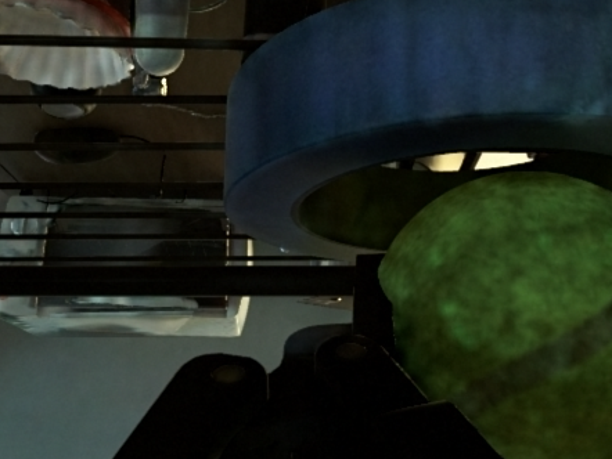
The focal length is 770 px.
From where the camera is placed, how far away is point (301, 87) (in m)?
0.13

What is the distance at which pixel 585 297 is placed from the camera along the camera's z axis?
0.12m

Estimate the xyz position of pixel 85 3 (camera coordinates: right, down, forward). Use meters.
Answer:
(-0.179, -0.184, 0.624)

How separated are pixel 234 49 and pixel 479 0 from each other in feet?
0.16

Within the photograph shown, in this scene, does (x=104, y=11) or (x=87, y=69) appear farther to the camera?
(x=87, y=69)

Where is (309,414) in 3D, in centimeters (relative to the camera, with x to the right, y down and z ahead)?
(0.1, 2.8, 11.7)

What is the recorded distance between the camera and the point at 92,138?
96.6cm

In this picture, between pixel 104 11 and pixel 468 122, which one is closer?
pixel 468 122

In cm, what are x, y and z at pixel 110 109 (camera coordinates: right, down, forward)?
(-23.3, -14.3, 92.1)

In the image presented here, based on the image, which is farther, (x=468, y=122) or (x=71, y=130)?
(x=71, y=130)

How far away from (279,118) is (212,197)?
1112 millimetres

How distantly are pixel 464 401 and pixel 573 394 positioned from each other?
0.02 m

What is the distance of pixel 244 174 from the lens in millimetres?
144

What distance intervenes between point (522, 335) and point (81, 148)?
0.422 ft

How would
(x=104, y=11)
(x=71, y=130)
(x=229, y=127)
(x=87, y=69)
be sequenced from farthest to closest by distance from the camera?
(x=71, y=130) → (x=87, y=69) → (x=104, y=11) → (x=229, y=127)

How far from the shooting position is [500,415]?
126 mm

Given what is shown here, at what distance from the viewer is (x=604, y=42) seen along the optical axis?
12.1 centimetres

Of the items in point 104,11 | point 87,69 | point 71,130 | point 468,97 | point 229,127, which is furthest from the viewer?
point 71,130

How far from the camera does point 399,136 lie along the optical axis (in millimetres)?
125

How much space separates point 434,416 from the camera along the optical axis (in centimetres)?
9.8

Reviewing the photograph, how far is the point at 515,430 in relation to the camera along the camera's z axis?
126 mm
